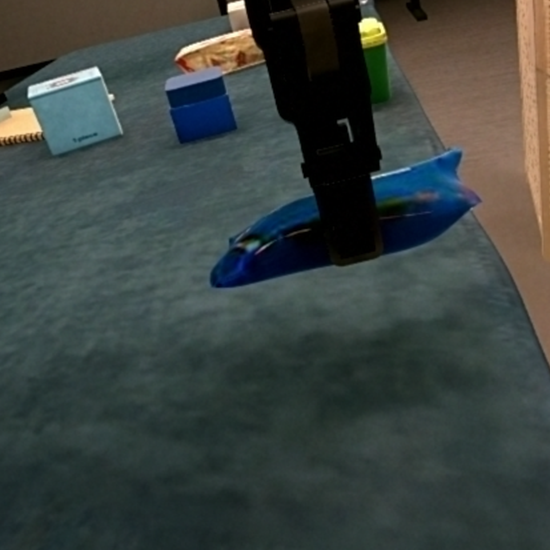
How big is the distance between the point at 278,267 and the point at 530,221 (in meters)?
1.70

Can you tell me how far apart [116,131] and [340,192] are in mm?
563

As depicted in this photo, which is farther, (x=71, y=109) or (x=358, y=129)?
(x=71, y=109)

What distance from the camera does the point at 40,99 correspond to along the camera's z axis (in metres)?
0.70

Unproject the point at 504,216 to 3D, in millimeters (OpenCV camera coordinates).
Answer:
(673, -173, 1853)

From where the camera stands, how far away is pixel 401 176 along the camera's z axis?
273 mm

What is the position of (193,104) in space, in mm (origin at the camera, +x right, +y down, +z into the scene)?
(-81, -171, 638)

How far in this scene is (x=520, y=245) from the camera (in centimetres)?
170.2

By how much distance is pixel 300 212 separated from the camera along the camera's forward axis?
0.27 metres

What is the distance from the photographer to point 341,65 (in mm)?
185

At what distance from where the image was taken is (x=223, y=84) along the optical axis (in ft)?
2.09

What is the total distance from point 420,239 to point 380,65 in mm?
387

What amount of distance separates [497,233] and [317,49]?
171.5 cm

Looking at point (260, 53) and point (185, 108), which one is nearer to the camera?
point (185, 108)

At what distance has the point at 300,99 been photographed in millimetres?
191

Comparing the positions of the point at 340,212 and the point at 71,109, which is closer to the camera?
the point at 340,212

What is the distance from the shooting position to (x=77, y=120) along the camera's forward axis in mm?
720
